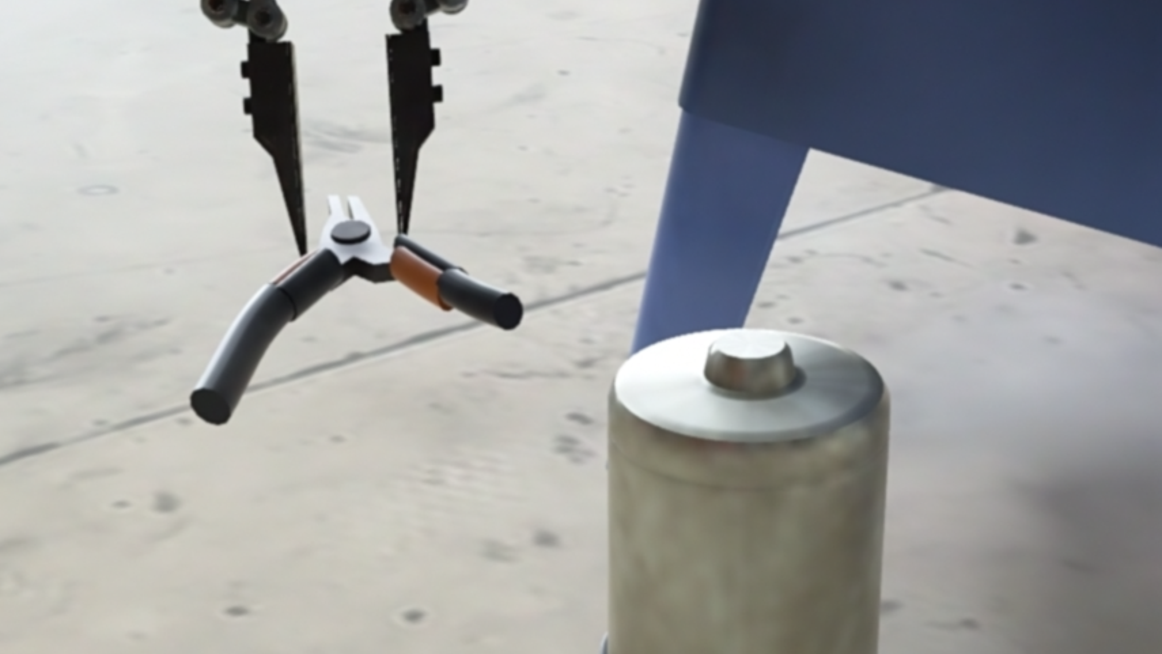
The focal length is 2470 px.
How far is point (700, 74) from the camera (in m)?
0.647
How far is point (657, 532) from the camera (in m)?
0.502
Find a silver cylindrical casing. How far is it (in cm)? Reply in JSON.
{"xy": [760, 505], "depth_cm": 48.9}
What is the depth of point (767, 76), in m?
0.630
